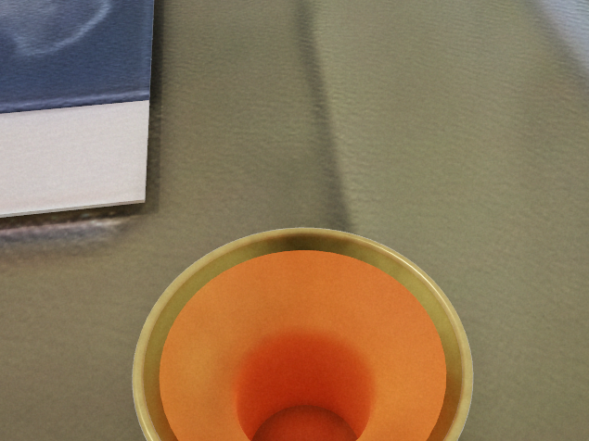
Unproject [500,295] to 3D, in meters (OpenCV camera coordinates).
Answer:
(0.053, 0.019, 0.160)

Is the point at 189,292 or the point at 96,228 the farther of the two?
the point at 96,228

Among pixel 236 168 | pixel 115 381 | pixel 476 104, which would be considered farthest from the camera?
pixel 476 104

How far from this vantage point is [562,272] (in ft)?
0.539

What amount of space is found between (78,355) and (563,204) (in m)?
0.140

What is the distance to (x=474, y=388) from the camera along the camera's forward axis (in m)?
0.142

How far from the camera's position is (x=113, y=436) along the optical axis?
13.6cm

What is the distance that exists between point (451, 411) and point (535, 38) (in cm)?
22.0

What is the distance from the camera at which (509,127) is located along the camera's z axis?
0.678 feet

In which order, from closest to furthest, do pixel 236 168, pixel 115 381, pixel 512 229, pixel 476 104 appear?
pixel 115 381 → pixel 512 229 → pixel 236 168 → pixel 476 104

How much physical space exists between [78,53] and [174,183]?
7.7 centimetres

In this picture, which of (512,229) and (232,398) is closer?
(232,398)

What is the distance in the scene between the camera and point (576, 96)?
21.8 cm

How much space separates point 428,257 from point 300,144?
5.9 centimetres

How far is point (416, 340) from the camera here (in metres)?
0.068

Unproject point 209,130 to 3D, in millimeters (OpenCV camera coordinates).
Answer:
(-28, -30, 209)

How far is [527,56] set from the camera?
0.771 ft

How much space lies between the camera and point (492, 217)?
0.179 m

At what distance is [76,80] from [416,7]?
0.454 ft

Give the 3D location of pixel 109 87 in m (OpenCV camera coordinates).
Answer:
(-0.063, -0.045, 0.217)

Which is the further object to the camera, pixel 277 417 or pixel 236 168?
pixel 236 168

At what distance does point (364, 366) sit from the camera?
7.2cm

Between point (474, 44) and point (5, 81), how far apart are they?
17.2 centimetres
